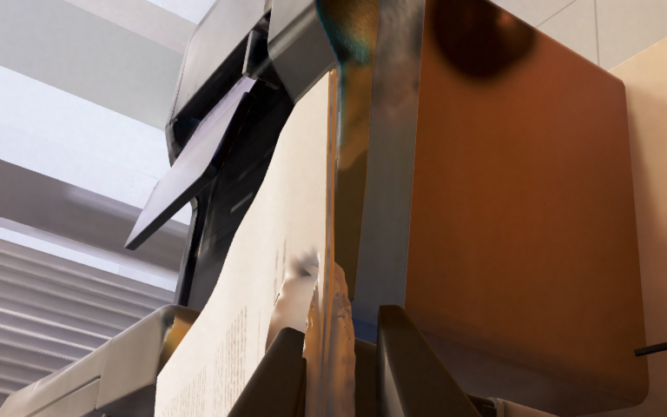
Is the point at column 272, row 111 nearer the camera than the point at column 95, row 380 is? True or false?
False
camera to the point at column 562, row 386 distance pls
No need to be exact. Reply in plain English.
That's 76 centimetres.
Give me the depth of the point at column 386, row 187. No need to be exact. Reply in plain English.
67 centimetres.
